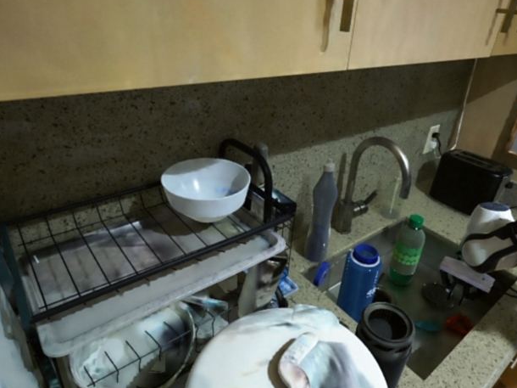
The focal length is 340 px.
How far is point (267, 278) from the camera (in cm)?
64.8
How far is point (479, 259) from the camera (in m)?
0.83
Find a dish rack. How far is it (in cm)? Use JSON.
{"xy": [109, 268], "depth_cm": 56.2}
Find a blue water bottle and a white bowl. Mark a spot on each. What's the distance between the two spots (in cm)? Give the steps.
Blue water bottle: pixel (366, 278), depth ≈ 85.6 cm
White bowl: pixel (207, 181), depth ≈ 69.9 cm
Difference in the image plane ≈ 43.6 cm
Depth difference = 85.6 − 69.9 = 15.7 cm
Straight-line distance = √(difference in the image plane² + depth difference²) = √(43.6² + 15.7²) = 46.3 cm
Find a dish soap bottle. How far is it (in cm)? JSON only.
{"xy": [323, 215], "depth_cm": 92.5}
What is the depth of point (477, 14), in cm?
61.9
